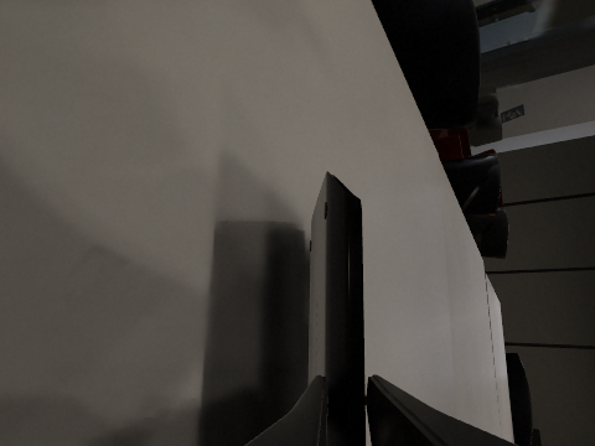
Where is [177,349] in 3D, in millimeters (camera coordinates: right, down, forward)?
(-39, 42, 121)

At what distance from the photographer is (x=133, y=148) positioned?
116mm

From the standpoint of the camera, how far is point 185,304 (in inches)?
4.94

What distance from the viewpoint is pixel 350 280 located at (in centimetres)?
10.5

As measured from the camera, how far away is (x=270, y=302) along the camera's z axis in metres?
0.166

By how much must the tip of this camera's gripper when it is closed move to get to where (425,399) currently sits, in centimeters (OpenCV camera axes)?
(12.0, 13.7, 26.7)

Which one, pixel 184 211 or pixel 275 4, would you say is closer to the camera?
pixel 184 211

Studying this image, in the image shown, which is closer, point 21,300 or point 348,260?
point 21,300

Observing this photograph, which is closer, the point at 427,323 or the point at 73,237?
the point at 73,237

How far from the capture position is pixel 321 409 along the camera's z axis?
0.067 m

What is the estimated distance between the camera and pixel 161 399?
11.3 cm

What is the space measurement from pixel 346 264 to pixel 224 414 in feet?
0.250

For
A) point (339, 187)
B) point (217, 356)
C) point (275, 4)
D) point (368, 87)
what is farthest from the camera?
point (368, 87)

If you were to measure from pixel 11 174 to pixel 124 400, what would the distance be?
0.066 metres

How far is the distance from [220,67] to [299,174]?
0.229ft

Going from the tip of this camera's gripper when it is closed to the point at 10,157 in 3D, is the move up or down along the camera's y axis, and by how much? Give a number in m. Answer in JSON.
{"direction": "up", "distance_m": 0.062}

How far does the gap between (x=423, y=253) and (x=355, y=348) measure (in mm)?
369

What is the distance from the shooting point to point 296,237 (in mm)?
192

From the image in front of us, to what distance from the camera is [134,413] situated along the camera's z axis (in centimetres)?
10.6

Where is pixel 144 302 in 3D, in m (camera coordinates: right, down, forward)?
(-0.046, 0.024, 0.113)

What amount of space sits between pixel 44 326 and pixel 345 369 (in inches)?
3.00

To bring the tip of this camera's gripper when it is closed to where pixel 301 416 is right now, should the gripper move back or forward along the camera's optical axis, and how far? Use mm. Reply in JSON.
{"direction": "back", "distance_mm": 42}

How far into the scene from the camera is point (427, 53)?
0.771m

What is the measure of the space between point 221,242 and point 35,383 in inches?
2.80

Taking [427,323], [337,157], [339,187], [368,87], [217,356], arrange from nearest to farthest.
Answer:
1. [339,187]
2. [217,356]
3. [337,157]
4. [368,87]
5. [427,323]

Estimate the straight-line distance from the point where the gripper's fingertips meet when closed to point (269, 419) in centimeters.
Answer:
6.9

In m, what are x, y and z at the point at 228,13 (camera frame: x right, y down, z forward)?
(-0.031, -0.095, 0.166)
